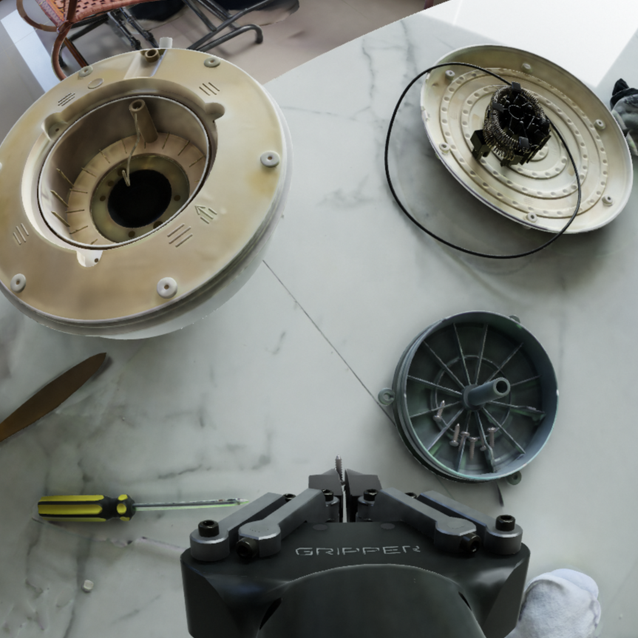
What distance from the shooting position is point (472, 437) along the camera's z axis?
0.297 meters

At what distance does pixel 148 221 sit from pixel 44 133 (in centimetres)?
8.7

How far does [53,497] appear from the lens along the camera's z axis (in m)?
0.268

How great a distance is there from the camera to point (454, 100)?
368 mm

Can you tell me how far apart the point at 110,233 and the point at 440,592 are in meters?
0.267

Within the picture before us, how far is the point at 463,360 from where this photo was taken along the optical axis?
305 millimetres

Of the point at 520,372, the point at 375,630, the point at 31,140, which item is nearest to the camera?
the point at 375,630

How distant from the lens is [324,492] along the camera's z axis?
15.8cm

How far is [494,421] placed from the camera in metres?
0.296

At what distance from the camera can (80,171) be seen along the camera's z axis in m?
0.278

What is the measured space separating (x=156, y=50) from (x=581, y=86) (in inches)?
14.54

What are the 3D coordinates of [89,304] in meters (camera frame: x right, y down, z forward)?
(-0.112, -0.008, 0.215)

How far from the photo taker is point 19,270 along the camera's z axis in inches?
8.59

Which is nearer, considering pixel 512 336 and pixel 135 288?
pixel 135 288

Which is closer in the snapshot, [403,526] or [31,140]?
[403,526]

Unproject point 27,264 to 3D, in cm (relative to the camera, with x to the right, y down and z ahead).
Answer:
(-15.2, -3.0, 21.8)

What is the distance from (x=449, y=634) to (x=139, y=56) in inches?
12.91
